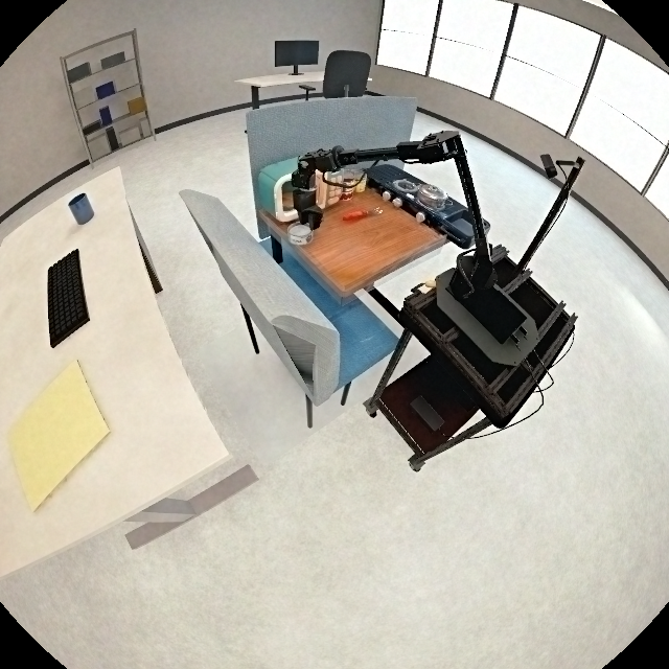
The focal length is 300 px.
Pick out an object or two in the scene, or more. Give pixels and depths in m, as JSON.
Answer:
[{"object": "computer keyboard", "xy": [71, 290], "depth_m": 0.551}, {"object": "blue cup", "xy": [79, 202], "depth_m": 0.677}]

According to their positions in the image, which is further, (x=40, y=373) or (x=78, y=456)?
(x=40, y=373)

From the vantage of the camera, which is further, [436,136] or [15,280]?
[15,280]

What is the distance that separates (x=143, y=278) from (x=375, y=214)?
26.47 inches

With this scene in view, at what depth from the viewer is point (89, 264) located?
629 mm

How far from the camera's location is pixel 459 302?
62.5cm

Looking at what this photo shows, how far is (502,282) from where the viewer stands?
76.4 centimetres

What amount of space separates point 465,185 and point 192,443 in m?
0.642

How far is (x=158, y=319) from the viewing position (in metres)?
0.544

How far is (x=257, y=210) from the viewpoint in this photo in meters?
0.820

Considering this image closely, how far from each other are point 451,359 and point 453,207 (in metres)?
0.534

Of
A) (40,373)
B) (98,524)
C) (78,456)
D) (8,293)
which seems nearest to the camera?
(98,524)

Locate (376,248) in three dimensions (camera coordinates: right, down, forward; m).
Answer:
(0.111, -0.226, 0.747)

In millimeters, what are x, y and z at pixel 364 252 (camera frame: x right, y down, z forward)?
(76, -210, 733)

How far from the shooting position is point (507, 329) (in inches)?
21.26

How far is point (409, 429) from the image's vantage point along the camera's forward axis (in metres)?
1.006

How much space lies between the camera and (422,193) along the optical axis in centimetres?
78.4

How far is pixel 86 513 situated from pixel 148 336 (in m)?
0.375
